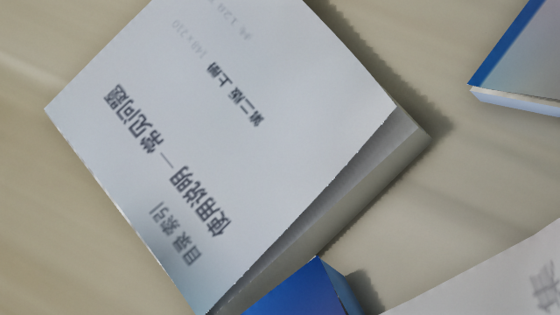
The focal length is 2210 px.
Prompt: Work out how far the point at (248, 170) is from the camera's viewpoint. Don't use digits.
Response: One thousand forty-nine millimetres

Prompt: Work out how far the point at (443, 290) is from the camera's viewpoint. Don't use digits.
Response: Nine hundred forty-five millimetres

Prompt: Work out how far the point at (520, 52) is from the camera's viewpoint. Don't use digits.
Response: Nine hundred ninety-six millimetres

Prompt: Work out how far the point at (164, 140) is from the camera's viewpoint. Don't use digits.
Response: One thousand ninety-one millimetres

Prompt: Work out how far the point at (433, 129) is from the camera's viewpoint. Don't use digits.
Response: One thousand twenty-five millimetres

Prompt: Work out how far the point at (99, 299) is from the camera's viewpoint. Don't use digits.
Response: One thousand ninety-eight millimetres

